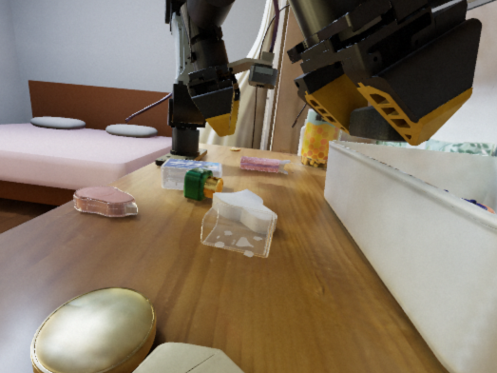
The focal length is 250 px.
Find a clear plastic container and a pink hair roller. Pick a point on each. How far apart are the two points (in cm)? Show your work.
Clear plastic container: pixel (230, 234), depth ~ 21.6 cm
Pink hair roller: pixel (275, 166), depth ~ 53.3 cm
Difference in the image plane ~ 12.5 cm
Depth difference = 53.3 - 21.6 = 31.7 cm
Distance = sqrt(difference in the image plane**2 + depth difference**2) = sqrt(12.5**2 + 31.7**2) = 34.1 cm
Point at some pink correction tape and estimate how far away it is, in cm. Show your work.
Location: (113, 206)
Edges: (74, 201), (135, 201)
Span in pixels = 135 - 74 = 61 px
Physical span ~ 6.6 cm
Distance = focal length * physical span / span in pixels = 250 * 6.6 / 61 = 27.0 cm
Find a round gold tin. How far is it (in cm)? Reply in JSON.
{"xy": [88, 322], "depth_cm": 12.3}
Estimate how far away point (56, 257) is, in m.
0.196
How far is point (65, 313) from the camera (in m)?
0.128
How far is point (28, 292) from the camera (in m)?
0.159
